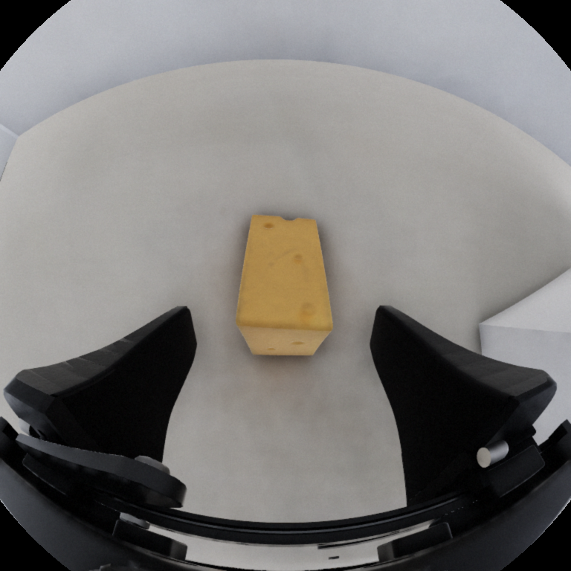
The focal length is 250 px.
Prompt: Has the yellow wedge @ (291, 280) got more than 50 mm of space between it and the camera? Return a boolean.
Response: True

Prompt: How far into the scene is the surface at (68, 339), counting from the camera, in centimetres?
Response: Around 12.7 cm.

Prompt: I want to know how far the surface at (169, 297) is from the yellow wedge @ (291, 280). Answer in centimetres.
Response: I get 7.6 cm.

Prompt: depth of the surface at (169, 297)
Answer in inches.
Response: That's 5.1 in.

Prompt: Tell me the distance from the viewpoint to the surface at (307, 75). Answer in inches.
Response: It's roughly 5.5 in from the lens.

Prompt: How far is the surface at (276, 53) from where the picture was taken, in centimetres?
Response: I'd say 13.5 cm.

